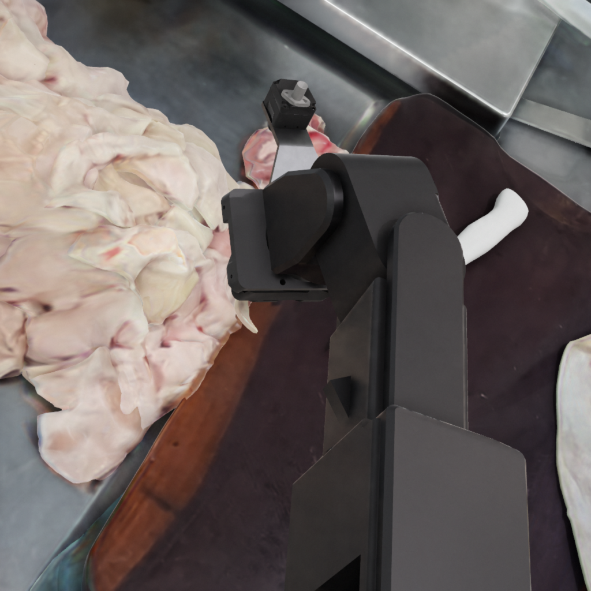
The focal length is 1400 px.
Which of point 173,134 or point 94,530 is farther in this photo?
point 173,134

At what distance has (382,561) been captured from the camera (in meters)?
0.61

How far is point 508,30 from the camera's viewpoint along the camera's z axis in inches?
55.70

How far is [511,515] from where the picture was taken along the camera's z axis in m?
0.66

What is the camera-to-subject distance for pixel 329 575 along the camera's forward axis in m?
0.64

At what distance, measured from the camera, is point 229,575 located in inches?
39.44

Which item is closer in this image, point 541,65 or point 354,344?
point 354,344

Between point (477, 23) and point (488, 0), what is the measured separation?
0.04 m

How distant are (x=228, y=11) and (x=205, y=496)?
53.5 centimetres

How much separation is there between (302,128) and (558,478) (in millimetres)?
409

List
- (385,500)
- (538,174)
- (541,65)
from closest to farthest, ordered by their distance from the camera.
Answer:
(385,500) → (538,174) → (541,65)

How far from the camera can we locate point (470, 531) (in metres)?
0.64

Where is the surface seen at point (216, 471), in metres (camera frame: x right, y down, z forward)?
(-0.059, 0.132, 1.043)

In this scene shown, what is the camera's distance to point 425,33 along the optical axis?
1.37 meters

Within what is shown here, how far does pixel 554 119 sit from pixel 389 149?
0.775 ft

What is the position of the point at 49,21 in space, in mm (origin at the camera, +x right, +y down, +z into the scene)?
(-224, -249, 1267)

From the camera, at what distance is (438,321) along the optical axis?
0.74m
